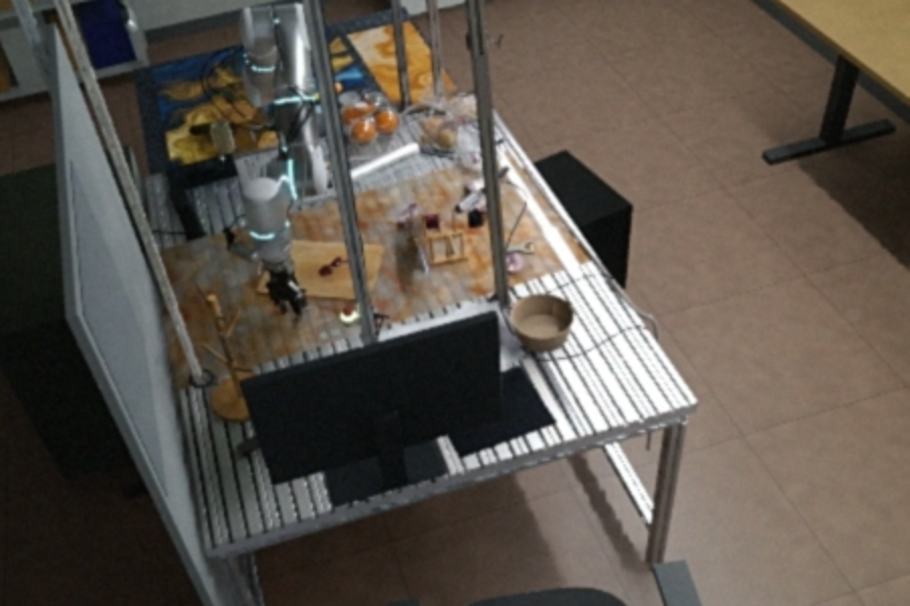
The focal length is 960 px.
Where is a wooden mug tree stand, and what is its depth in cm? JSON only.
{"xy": [237, 413], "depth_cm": 240.7}
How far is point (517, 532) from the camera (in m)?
2.970
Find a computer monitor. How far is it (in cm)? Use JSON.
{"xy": [305, 425], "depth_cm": 201.0}
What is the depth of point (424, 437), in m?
2.144
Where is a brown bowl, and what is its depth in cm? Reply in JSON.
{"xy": [541, 328], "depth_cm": 252.5}
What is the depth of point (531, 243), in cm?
276.6
